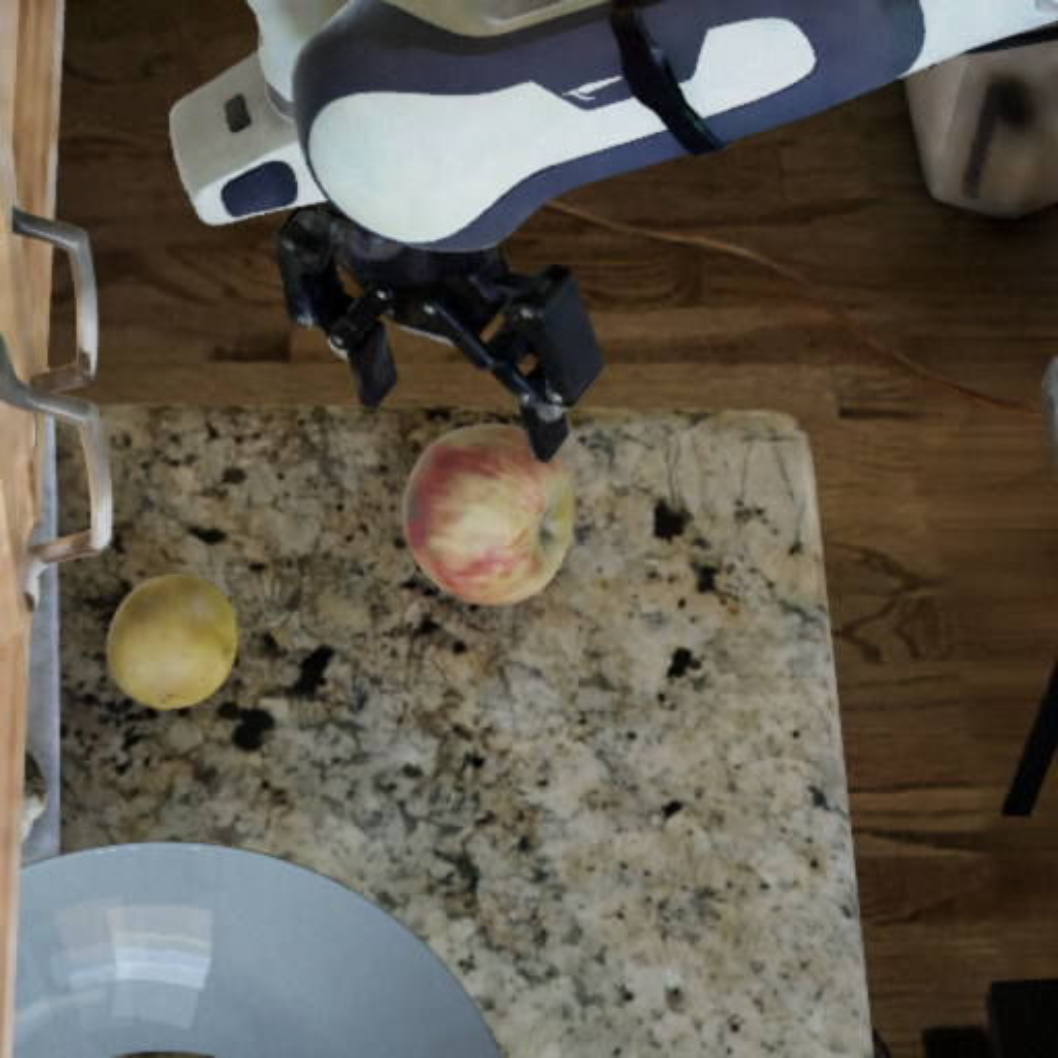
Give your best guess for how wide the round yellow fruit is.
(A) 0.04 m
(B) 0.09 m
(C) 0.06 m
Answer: (C)
